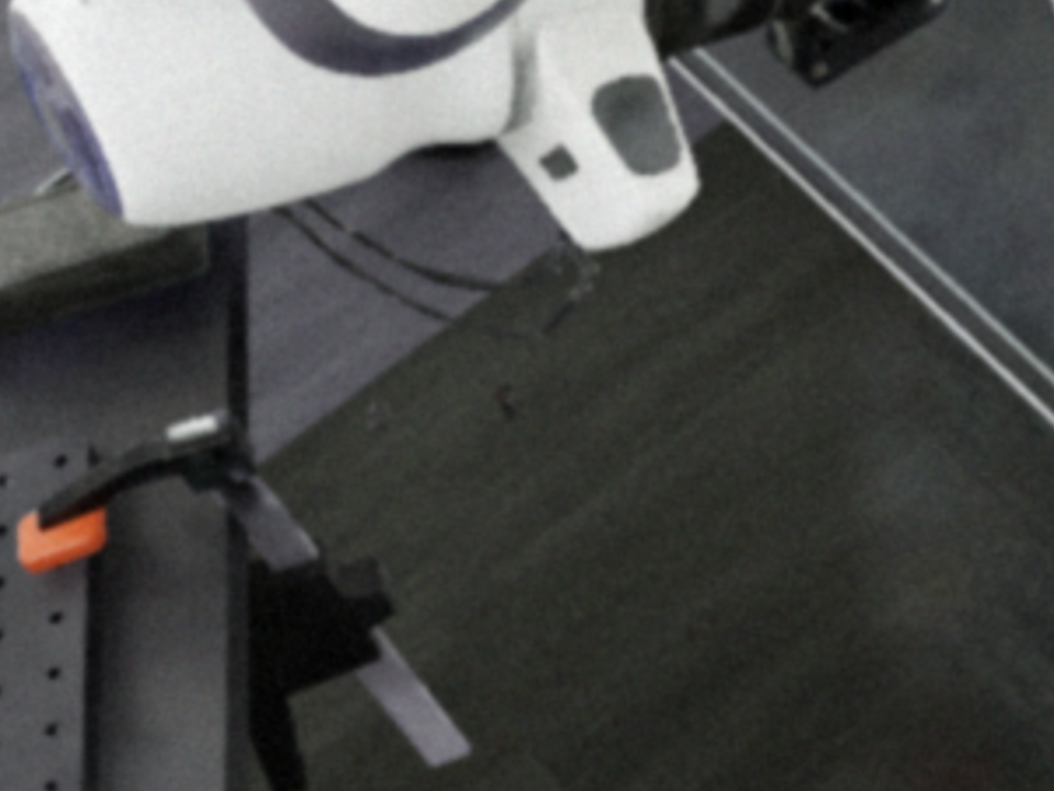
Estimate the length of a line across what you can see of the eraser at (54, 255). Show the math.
Physical size ~ 5.6 cm
Opposite edges: (33, 192), (74, 314)
Apparent size = sqrt((74 - 33)**2 + (314 - 192)**2) = 129 px
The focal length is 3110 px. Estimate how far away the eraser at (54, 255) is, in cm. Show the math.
Distance from the camera = focal length * physical size / apparent size = 3110 * 5.6 / 129 = 135.0 cm
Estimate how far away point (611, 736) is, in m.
2.28
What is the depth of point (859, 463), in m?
2.35
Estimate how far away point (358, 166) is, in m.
0.92
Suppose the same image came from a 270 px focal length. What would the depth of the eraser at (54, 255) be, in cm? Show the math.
Distance from the camera = focal length * physical size / apparent size = 270 * 5.6 / 129 = 11.7 cm
